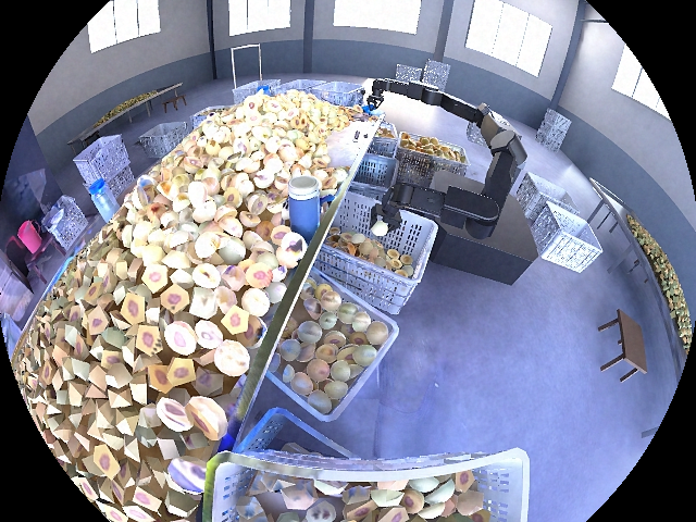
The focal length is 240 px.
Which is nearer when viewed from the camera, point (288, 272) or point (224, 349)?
point (224, 349)

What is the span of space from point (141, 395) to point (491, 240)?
1295 mm

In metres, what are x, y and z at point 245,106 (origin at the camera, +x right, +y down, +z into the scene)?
(-0.401, -0.605, 0.756)

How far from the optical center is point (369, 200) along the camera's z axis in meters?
1.056

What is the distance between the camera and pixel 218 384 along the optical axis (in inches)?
14.62

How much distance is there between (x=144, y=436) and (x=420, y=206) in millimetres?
882

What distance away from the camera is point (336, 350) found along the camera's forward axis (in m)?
0.653

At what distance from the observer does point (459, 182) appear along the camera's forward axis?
1293 mm

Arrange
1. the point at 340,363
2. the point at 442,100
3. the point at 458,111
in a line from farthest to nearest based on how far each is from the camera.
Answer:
the point at 442,100 > the point at 458,111 > the point at 340,363

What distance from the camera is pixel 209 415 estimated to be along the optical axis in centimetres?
29.7

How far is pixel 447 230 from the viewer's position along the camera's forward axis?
100.7cm

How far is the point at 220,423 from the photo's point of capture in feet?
1.002

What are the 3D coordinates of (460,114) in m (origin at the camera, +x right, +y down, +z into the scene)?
(0.587, -0.763, 1.015)

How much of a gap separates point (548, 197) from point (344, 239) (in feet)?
5.391

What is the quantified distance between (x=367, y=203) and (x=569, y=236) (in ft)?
4.447

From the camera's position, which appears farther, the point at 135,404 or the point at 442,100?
the point at 442,100

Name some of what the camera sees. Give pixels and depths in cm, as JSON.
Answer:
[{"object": "crate", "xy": [552, 247], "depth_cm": 122.1}, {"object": "blue flask", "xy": [309, 206], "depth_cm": 59.8}]

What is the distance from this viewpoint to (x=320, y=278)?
78.5cm
